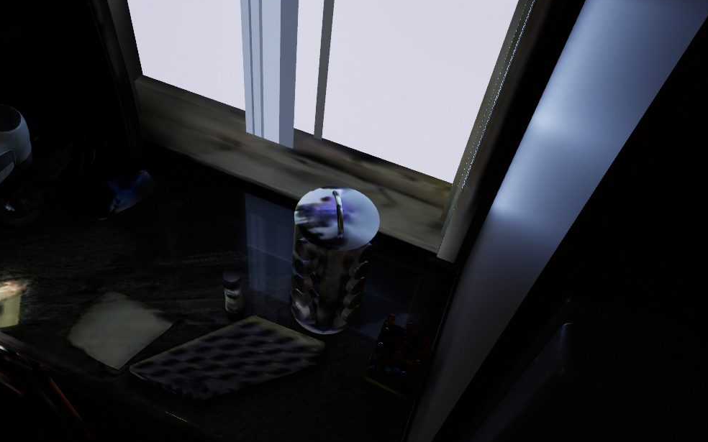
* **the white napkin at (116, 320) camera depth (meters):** 1.35
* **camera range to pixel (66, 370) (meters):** 1.26
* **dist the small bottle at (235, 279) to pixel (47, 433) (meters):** 1.28
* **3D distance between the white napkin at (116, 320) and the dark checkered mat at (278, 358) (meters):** 0.40
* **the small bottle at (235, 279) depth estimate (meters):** 1.30
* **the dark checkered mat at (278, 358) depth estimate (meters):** 1.31
